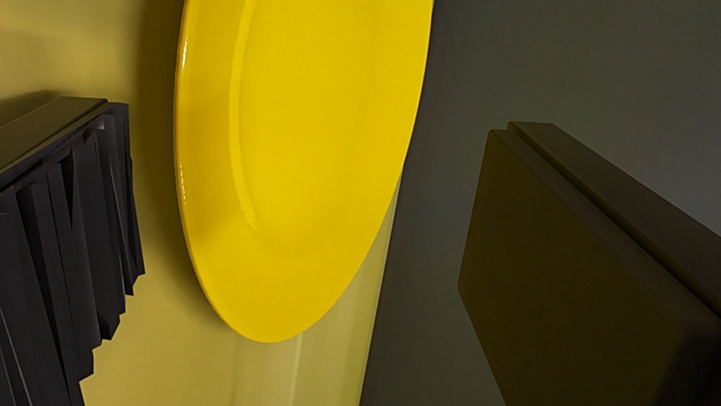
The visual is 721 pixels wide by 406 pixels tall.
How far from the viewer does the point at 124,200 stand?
0.073m

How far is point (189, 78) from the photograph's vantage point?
0.086m

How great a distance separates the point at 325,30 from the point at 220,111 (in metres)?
0.056

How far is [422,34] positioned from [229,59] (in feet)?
0.386

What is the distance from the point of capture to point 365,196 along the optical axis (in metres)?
0.198

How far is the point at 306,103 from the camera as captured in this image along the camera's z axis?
0.147 m

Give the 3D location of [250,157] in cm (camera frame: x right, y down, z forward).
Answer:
(-2.6, -1.1, 12.6)

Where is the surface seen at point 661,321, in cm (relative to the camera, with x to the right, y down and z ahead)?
(2.1, 0.8, 3.9)

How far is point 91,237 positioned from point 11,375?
21mm

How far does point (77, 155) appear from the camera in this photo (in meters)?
0.058

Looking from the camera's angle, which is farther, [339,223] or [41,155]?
[339,223]

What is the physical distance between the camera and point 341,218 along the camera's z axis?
18.4cm

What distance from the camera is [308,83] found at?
145 mm

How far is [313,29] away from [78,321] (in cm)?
10.2

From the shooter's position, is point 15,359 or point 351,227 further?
point 351,227

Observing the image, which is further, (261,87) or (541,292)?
(261,87)

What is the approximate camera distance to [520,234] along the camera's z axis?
6.5cm

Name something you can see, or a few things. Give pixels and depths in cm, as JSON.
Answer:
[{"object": "yellow plate", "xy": [295, 206], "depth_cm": 15.5}]
